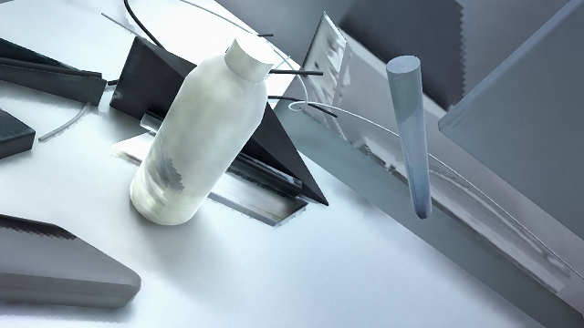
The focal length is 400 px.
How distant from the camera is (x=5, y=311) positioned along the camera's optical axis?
11.28 inches

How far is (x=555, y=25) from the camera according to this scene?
47.7 centimetres

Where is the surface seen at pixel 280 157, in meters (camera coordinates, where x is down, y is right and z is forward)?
(-0.009, -0.015, 0.517)

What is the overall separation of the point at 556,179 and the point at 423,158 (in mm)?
189

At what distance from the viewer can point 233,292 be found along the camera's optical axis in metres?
0.399

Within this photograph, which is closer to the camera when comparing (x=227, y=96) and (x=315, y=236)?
(x=227, y=96)

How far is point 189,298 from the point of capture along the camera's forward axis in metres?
0.370

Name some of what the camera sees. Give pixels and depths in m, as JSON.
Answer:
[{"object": "drinking bottle", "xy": [175, 181], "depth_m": 0.355}]

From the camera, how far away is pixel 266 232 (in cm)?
47.6

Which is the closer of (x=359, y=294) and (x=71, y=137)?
(x=71, y=137)

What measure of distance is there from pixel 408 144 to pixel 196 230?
0.335 m

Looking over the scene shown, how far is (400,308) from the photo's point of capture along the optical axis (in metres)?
0.521

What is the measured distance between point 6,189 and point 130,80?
15.8 cm

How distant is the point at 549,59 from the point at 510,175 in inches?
7.00

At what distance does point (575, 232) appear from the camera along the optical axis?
0.626 meters

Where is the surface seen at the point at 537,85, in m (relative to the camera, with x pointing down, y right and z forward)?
(-0.102, 0.319, 0.517)

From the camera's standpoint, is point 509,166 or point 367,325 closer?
point 367,325

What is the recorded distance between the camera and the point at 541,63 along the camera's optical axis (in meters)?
0.502
